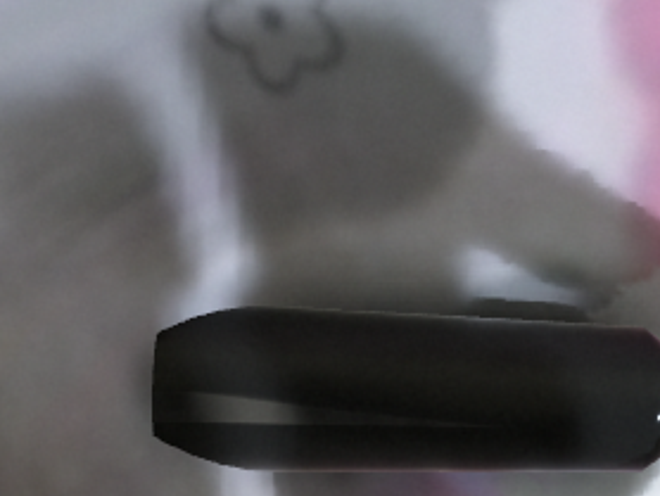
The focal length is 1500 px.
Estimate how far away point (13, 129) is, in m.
0.14
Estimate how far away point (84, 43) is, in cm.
14.0
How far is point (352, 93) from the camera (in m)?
0.15
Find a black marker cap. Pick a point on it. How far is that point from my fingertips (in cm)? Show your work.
Where the fingertips would meet: pixel (392, 404), depth ≈ 13.4 cm
Black marker cap: pixel (457, 392), depth ≈ 14.0 cm
Forward = object depth - fingertip depth = 14.0 - 13.4 = 0.6 cm
Right of the fingertips ≈ 0.6 cm
Down from the fingertips ≈ -0.1 cm
Total distance = sqrt(forward^2 + right^2 + down^2) = sqrt(0.6^2 + 0.6^2 + (-0.1)^2) = 0.9 cm
